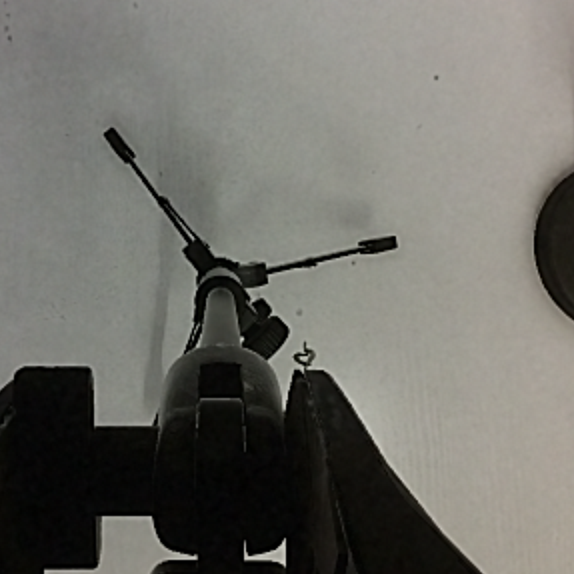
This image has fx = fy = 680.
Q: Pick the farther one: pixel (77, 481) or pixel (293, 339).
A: pixel (293, 339)
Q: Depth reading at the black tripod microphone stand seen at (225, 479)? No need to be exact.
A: 0.08m
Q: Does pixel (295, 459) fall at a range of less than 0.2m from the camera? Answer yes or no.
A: yes
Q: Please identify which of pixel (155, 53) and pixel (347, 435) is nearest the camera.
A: pixel (347, 435)
